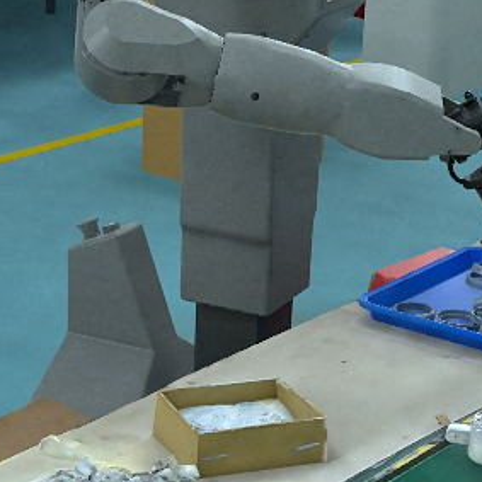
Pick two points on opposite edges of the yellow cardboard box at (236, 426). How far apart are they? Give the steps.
Physical span ≈ 19.9 cm
Endpoints: (155, 437), (326, 416)
Apparent span = √((326 - 155)² + (437 - 416)²) = 172 px
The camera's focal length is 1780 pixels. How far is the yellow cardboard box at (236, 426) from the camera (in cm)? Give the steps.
Depth = focal length · physical span / apparent span = 1780 · 19.9 / 172 = 205.9 cm
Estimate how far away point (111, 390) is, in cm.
287.6
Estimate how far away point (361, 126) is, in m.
2.15
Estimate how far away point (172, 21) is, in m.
2.11
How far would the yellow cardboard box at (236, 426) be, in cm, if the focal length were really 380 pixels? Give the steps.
Depth = focal length · physical span / apparent span = 380 · 19.9 / 172 = 44.0 cm
